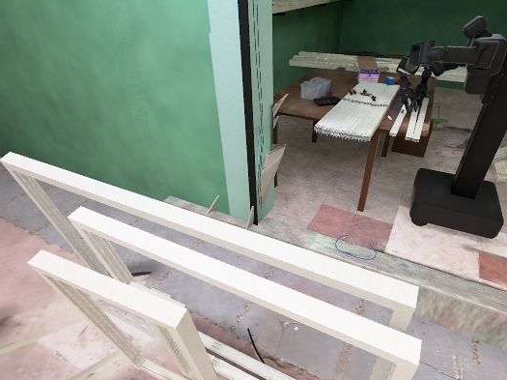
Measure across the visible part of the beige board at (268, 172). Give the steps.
Physical size: about 39.2 cm
Opposite edges: (259, 197), (277, 148)
Apparent size = sqrt((277 - 259)^2 + (197 - 148)^2) = 52 px
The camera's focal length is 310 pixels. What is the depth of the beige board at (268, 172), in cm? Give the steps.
Distance = focal length * physical size / apparent size = 310 * 39.2 / 52 = 233.7 cm
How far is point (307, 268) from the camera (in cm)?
83.1
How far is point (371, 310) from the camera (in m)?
2.148
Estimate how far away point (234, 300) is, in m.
2.222
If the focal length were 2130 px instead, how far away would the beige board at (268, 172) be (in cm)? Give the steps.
Distance = focal length * physical size / apparent size = 2130 * 39.2 / 52 = 1605.7 cm
